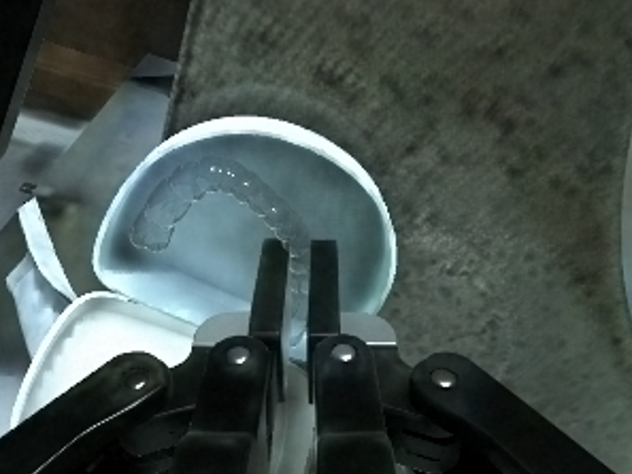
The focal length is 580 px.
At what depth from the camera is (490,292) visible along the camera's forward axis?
0.609 ft

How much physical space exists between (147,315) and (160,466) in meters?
0.06

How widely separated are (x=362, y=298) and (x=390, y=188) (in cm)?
3.6

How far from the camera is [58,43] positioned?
1013 mm

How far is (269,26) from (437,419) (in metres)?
0.10

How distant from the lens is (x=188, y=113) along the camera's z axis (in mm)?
151

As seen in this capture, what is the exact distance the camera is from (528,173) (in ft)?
0.53

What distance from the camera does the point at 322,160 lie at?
157mm

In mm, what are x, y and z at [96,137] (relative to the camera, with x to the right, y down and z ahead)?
(-281, -130, 744)

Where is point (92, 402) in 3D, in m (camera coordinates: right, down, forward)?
(-0.039, 0.029, 0.104)

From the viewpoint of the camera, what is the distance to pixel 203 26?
0.14 metres

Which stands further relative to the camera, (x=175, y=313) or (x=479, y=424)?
(x=175, y=313)

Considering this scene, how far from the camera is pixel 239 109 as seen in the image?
0.495ft

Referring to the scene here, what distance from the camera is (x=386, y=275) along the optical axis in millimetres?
164

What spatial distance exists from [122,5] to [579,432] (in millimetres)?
988
